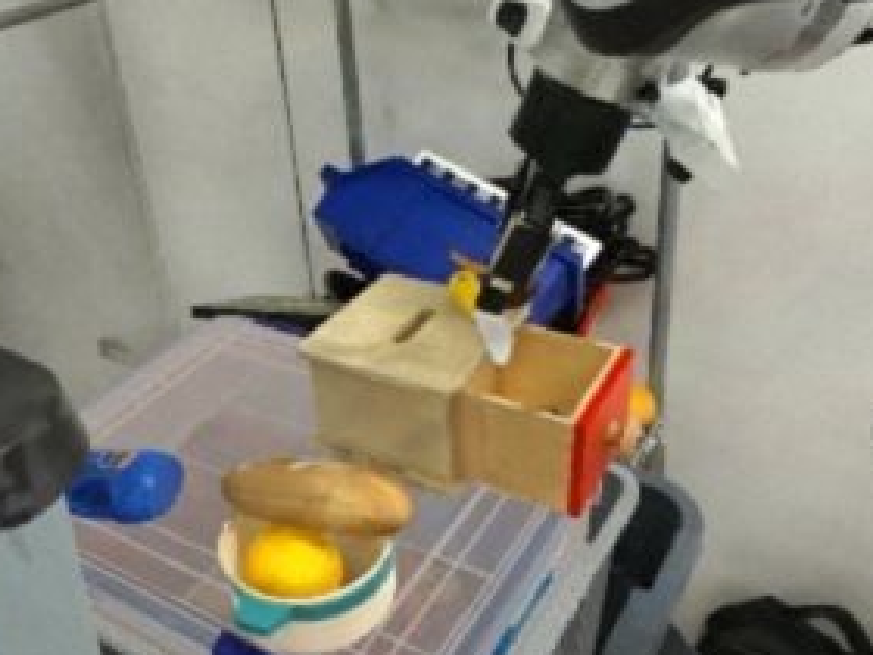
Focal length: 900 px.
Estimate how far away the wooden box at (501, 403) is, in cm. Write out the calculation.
True span ≈ 27.6 cm
Edge pixels: (299, 357), (639, 435)
Span in the image = √((639 − 299)² + (435 − 357)²) = 349 px
Distance = focal length × true span ÷ span in the image = 900 × 27.6 ÷ 349 = 71.2 cm
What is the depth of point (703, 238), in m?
1.26
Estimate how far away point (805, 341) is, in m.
1.25
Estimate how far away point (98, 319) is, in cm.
189.2
